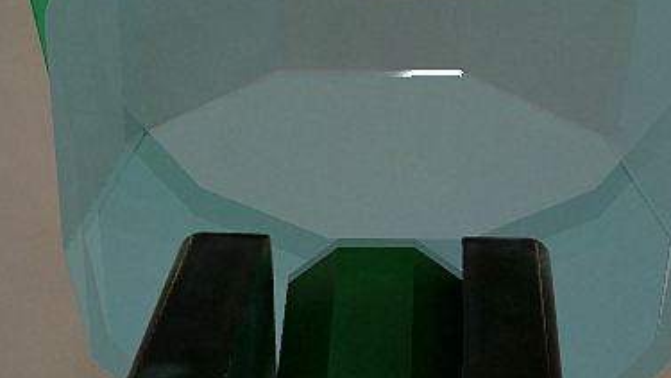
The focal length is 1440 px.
the depth at pixel 294,307?
A: 4 centimeters
B: 7 centimeters
C: 13 centimeters
D: 22 centimeters
-> C
what's the real distance pixel 476,283 to pixel 204,305
A: 1 centimeter
B: 2 centimeters
-> B
Tell me the distance between the camera and pixel 410,316.
A: 20 centimeters
B: 12 centimeters
-> B
Of the two, pixel 271,253 and pixel 543,364, which one is farther back?
A: pixel 271,253
B: pixel 543,364
-> A
what's the real distance pixel 543,364 to pixel 294,307
A: 3 centimeters
B: 1 centimeter
C: 2 centimeters
-> A
For pixel 11,260 and pixel 476,283, which is farther from the camera?
A: pixel 11,260
B: pixel 476,283
-> A
